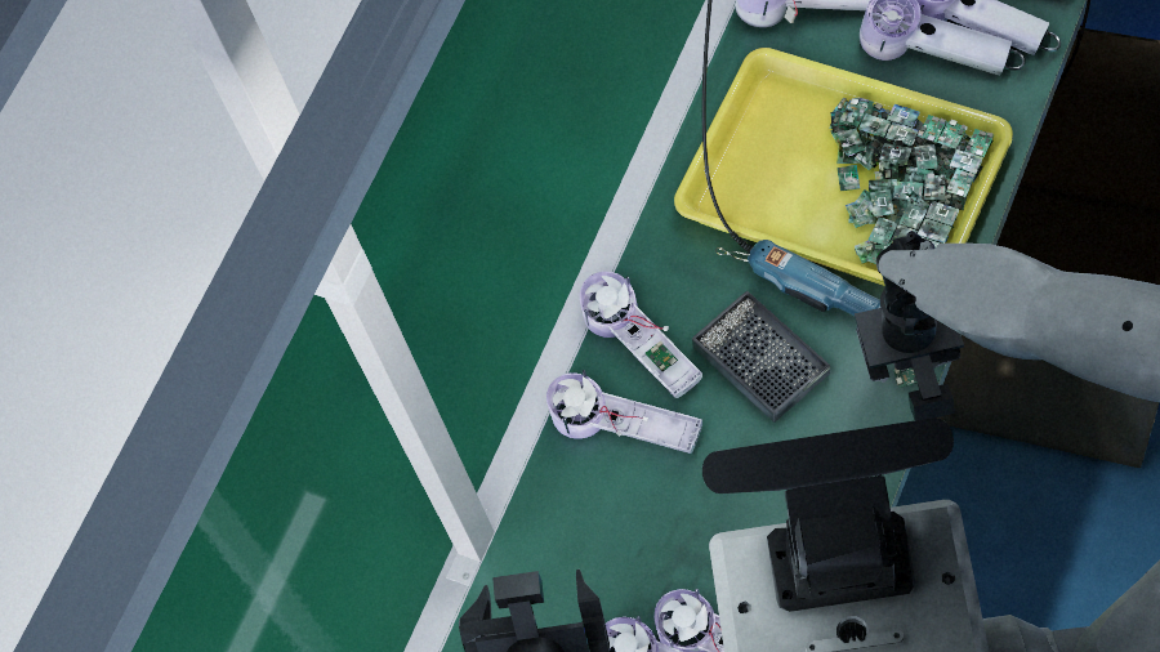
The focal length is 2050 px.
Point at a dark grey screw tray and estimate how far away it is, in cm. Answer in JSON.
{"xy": [761, 348], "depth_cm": 232.9}
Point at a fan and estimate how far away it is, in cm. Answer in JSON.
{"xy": [996, 19], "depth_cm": 242.8}
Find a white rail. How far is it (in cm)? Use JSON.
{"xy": [660, 139], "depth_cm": 248.3}
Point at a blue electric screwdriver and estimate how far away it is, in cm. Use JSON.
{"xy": [792, 275], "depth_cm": 233.7}
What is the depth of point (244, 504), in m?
2.37
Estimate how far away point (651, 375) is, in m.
2.35
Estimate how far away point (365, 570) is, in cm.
230.8
